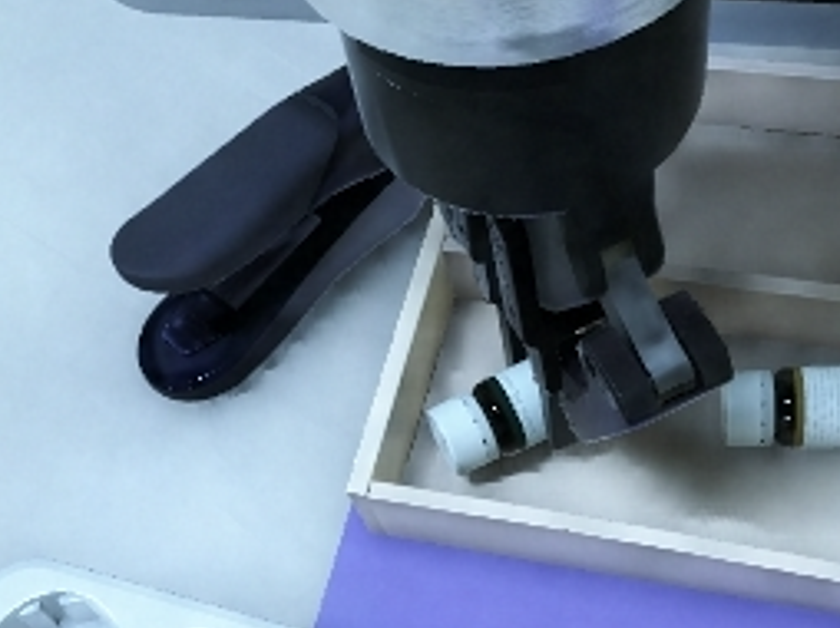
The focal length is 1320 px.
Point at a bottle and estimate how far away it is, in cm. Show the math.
Position in the image: (510, 411)
Opposite edges: (492, 376), (527, 449)
Size in pixels = sqrt((527 - 492)^2 + (449 - 376)^2) = 81 px
True size: about 2.4 cm
Distance from the camera = focal length * true size / size in pixels = 1320 * 2.4 / 81 = 39.1 cm
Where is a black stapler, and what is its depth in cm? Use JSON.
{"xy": [233, 216], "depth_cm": 40.0}
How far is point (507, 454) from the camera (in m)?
0.392
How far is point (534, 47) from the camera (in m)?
0.221
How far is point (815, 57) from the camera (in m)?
0.477
